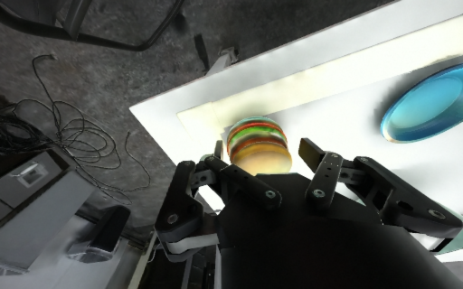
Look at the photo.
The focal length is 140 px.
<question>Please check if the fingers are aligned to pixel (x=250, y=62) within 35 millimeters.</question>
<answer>no</answer>
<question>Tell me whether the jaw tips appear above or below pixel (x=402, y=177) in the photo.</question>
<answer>above</answer>
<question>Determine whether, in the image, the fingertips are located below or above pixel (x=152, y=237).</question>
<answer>above</answer>
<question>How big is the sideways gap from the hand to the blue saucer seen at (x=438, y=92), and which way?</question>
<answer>right: 196 millimeters</answer>
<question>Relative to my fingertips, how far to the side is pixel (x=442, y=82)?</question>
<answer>right: 192 millimeters</answer>
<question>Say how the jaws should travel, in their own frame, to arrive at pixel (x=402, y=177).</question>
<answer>right: 273 millimeters / down: 91 millimeters / forward: 45 millimeters</answer>
